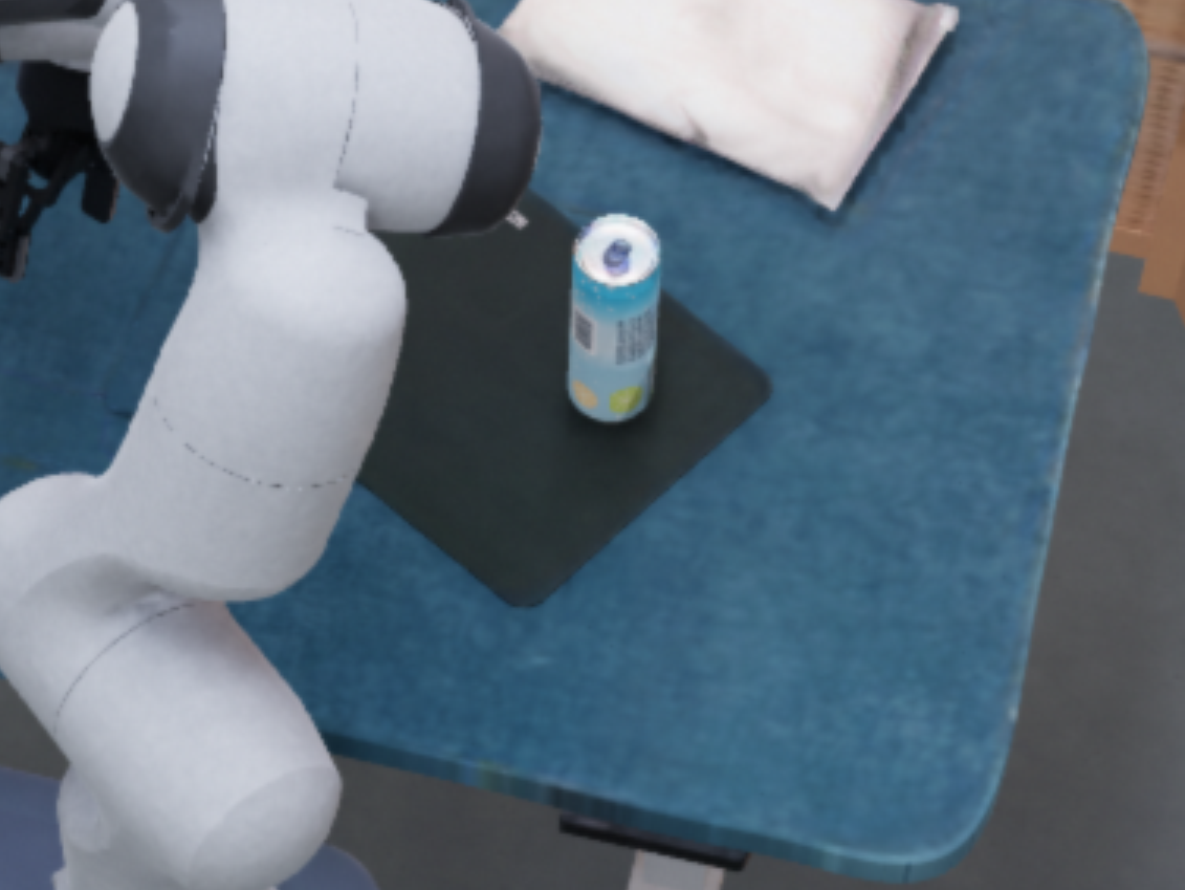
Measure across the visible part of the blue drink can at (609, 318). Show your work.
True size ≈ 5.2 cm
Endpoints: (572, 317), (656, 320)
Size in the image = √((656 − 572)² + (320 − 317)²) = 84 px
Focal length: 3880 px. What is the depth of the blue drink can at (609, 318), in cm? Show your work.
Distance from the camera = focal length × true size / size in the image = 3880 × 5.2 / 84 = 240.2 cm
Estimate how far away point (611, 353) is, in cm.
243.0
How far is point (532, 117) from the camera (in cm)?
184.8
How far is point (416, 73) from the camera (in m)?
1.822
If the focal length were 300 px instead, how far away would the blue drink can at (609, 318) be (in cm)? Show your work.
Distance from the camera = focal length × true size / size in the image = 300 × 5.2 / 84 = 18.6 cm
